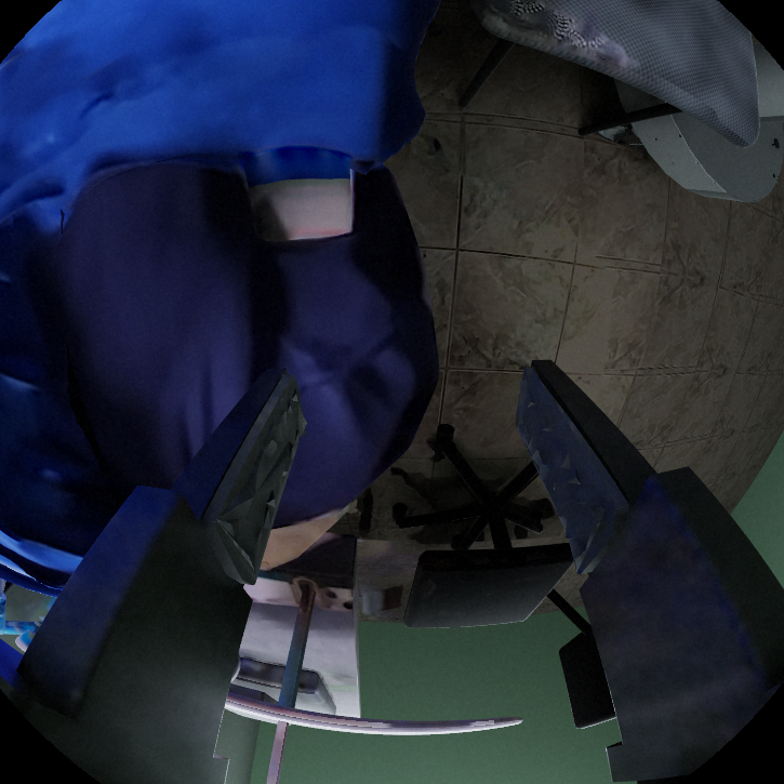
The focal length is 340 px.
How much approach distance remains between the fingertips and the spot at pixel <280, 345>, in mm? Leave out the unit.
34

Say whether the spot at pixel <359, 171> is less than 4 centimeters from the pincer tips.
no

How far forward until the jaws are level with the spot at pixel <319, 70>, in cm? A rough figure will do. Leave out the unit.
4

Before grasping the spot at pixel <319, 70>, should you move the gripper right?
no

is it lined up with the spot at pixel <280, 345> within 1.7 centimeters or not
no

